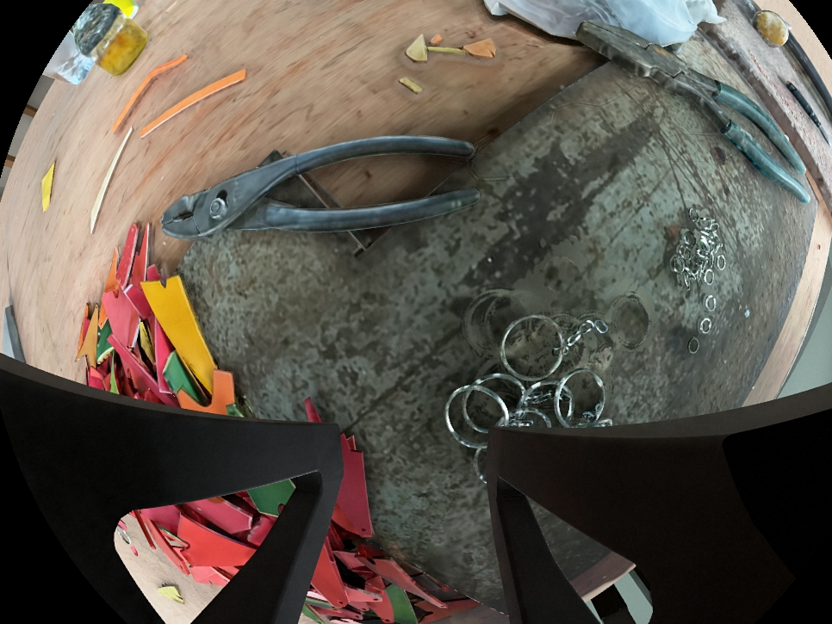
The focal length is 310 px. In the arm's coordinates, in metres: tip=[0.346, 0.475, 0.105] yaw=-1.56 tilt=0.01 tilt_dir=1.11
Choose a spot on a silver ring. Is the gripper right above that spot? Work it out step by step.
Silver ring: pixel (555, 326)
Going straight down, the gripper lands at: (425, 389)
Error right in the image ~ 0.052 m
Error up in the image ~ 0.025 m
Image right, in the arm's axes = (cos(yaw), sin(yaw)) = (cos(-1.56), sin(-1.56)) = (0.011, -1.000)
Image up, in the arm's axes = (-sin(yaw), cos(yaw)) = (1.000, 0.011)
Move = error right * image right + error up * image up = 0.052 * (0.011, -1.000) + 0.025 * (1.000, 0.011) = (0.026, -0.052) m
Target = tip + move = (0.346, 0.475) + (0.026, -0.052) = (0.372, 0.423) m
Length of the move = sqrt(0.026**2 + (-0.052)**2) = 0.058 m
Lined up (within 0.02 m)? 0.058 >= 0.02, so no
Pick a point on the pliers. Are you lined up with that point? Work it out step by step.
Pliers: pixel (625, 50)
Going straight down, the gripper lands at: (425, 389)
Error right in the image ~ 0.107 m
Error up in the image ~ 0.172 m
Image right, in the arm's axes = (cos(yaw), sin(yaw)) = (cos(-1.56), sin(-1.56)) = (0.011, -1.000)
Image up, in the arm's axes = (-sin(yaw), cos(yaw)) = (1.000, 0.011)
Move = error right * image right + error up * image up = 0.107 * (0.011, -1.000) + 0.172 * (1.000, 0.011) = (0.173, -0.105) m
Target = tip + move = (0.346, 0.475) + (0.173, -0.105) = (0.519, 0.370) m
Length of the move = sqrt(0.173**2 + (-0.105)**2) = 0.202 m
Lined up (within 0.02 m)? 0.202 >= 0.02, so no
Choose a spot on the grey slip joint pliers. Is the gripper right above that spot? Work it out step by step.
Grey slip joint pliers: pixel (233, 198)
Going straight down, the gripper lands at: (425, 389)
Error right in the image ~ -0.088 m
Error up in the image ~ 0.082 m
Image right, in the arm's axes = (cos(yaw), sin(yaw)) = (cos(-1.56), sin(-1.56)) = (0.011, -1.000)
Image up, in the arm's axes = (-sin(yaw), cos(yaw)) = (1.000, 0.011)
Move = error right * image right + error up * image up = -0.088 * (0.011, -1.000) + 0.082 * (1.000, 0.011) = (0.081, 0.089) m
Target = tip + move = (0.346, 0.475) + (0.081, 0.089) = (0.427, 0.564) m
Length of the move = sqrt(0.081**2 + 0.089**2) = 0.120 m
Lined up (within 0.02 m)? 0.120 >= 0.02, so no
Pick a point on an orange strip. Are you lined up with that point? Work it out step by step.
Orange strip: pixel (169, 114)
Going straight down, the gripper lands at: (425, 389)
Error right in the image ~ -0.193 m
Error up in the image ~ 0.170 m
Image right, in the arm's axes = (cos(yaw), sin(yaw)) = (cos(-1.56), sin(-1.56)) = (0.011, -1.000)
Image up, in the arm's axes = (-sin(yaw), cos(yaw)) = (1.000, 0.011)
Move = error right * image right + error up * image up = -0.193 * (0.011, -1.000) + 0.170 * (1.000, 0.011) = (0.168, 0.195) m
Target = tip + move = (0.346, 0.475) + (0.168, 0.195) = (0.514, 0.670) m
Length of the move = sqrt(0.168**2 + 0.195**2) = 0.257 m
Lined up (within 0.02 m)? 0.257 >= 0.02, so no
